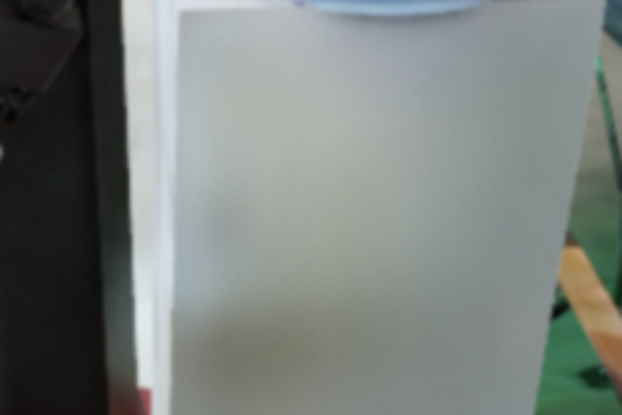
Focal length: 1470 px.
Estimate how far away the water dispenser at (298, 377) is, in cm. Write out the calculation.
Real size: about 30.9 cm
Endpoints: (153, 377), (539, 378)
Apparent size = sqrt((539 - 153)^2 + (378 - 377)^2) = 386 px
Depth = focal length * real size / apparent size = 1470 * 30.9 / 386 = 117.7 cm
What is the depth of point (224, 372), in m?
1.152
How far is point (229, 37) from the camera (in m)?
1.007
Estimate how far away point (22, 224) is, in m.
1.722
